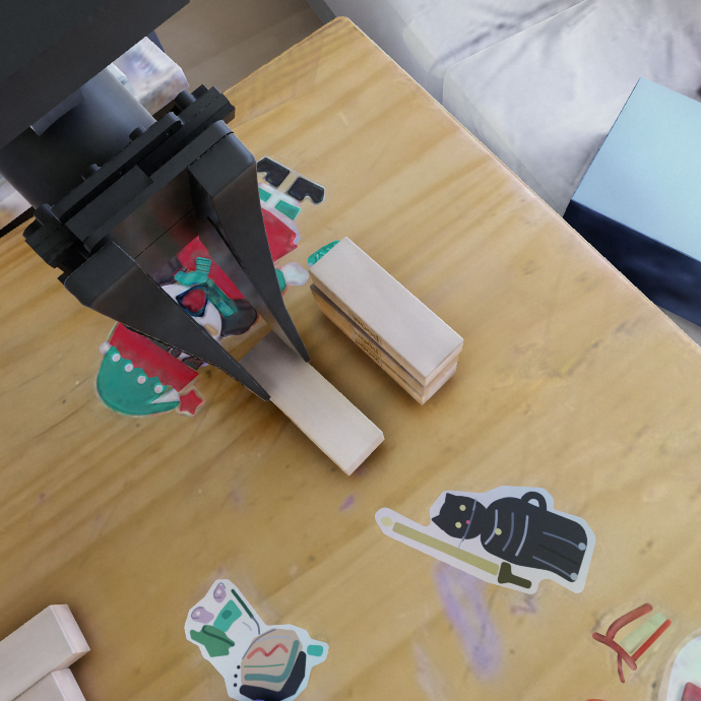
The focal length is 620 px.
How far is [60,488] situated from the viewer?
31.3 cm

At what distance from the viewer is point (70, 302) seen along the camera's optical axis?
1.148 ft

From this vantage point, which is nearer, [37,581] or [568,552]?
[568,552]

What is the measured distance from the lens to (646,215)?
0.835m

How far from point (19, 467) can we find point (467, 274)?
0.250 m

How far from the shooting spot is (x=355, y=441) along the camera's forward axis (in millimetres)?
282

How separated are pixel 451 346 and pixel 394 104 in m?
0.179

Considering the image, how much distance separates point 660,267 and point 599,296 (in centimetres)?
61.7

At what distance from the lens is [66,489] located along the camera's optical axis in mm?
313

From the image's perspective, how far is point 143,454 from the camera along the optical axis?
1.032 feet

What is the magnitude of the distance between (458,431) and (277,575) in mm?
108

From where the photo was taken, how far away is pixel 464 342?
316 millimetres

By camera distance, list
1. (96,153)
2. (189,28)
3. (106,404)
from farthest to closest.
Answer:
(189,28) → (106,404) → (96,153)

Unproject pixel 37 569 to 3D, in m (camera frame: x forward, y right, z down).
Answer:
(0.301, -0.150, 0.105)

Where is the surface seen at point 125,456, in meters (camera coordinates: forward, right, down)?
(0.315, -0.113, 0.053)

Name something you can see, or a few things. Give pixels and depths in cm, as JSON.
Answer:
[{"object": "wooden block", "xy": [22, 658], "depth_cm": 27.3}]

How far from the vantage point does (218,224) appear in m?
0.227

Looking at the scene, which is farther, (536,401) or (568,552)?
(536,401)
